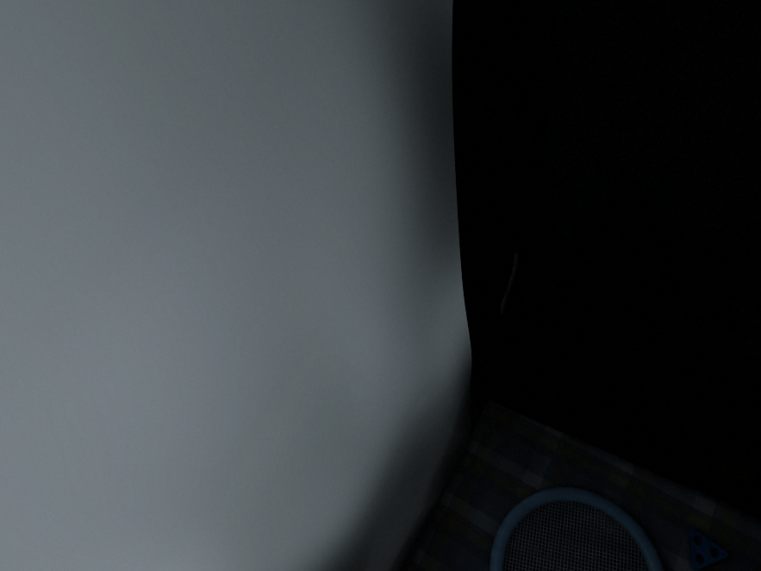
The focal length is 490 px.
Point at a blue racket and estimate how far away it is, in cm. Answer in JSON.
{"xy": [637, 533], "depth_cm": 68.3}
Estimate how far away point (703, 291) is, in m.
0.952
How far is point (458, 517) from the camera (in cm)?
74.6
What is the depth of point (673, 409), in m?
1.347
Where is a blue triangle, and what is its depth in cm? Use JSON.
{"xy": [705, 542], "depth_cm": 67.2}
